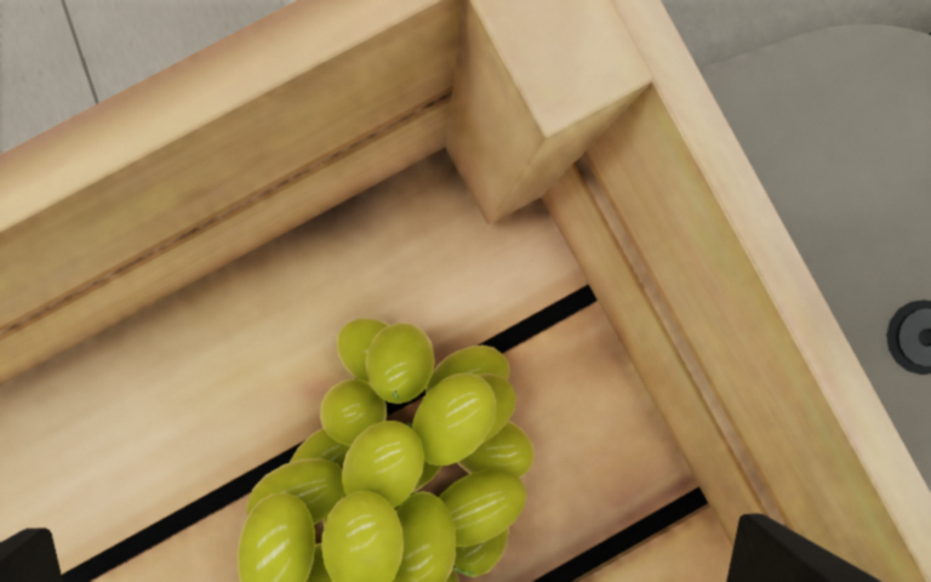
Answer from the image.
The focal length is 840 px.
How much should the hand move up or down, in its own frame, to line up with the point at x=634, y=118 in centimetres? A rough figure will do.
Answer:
up: 4 centimetres
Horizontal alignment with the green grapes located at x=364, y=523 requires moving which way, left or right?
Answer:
left
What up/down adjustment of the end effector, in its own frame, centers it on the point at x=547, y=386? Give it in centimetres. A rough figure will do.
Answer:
down: 6 centimetres
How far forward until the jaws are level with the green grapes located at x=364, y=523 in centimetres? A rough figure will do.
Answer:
6 centimetres
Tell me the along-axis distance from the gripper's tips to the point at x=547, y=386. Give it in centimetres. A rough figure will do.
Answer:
14 centimetres
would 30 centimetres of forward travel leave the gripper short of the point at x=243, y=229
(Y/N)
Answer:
N
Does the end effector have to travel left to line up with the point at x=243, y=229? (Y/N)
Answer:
Y
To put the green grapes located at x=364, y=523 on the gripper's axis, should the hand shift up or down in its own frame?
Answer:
down
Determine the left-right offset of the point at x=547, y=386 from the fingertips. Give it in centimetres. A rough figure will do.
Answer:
right: 4 centimetres
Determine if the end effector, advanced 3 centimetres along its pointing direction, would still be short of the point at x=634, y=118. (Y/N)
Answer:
Y
